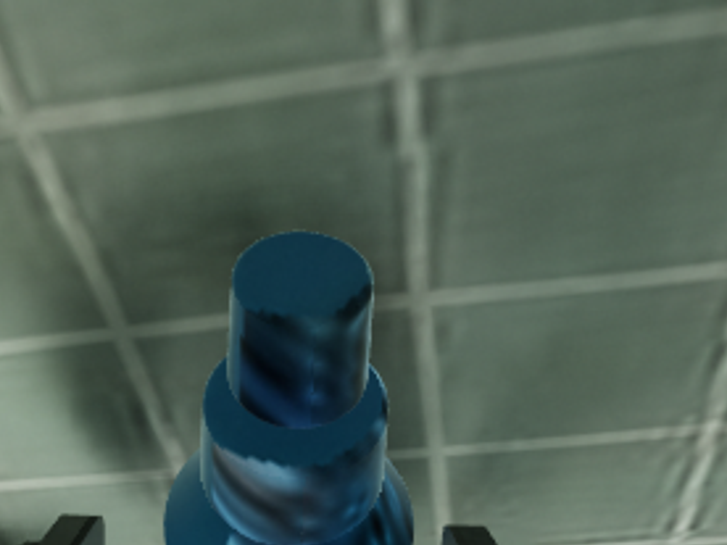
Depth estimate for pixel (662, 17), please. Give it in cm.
Approx. 10.2 centimetres.
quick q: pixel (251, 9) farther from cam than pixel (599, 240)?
No.
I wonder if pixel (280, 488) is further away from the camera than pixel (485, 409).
No.
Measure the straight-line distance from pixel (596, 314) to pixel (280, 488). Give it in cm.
Approx. 5.7 centimetres.
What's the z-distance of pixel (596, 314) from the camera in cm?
Approx. 13.4 centimetres.
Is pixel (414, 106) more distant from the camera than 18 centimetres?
No.
